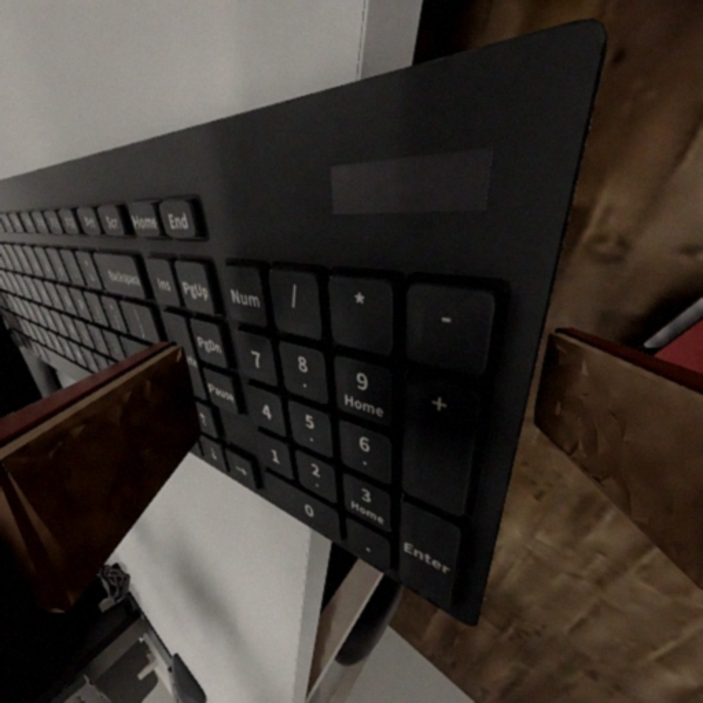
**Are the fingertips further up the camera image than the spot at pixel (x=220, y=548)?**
Yes.

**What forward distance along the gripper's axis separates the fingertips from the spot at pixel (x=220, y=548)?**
About 11.1 centimeters.

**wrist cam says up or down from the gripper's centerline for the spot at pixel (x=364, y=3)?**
Shift up, then it points at the spot at pixel (x=364, y=3).

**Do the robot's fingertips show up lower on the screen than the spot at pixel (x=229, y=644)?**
No.

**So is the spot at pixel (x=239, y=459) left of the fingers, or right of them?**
Left!

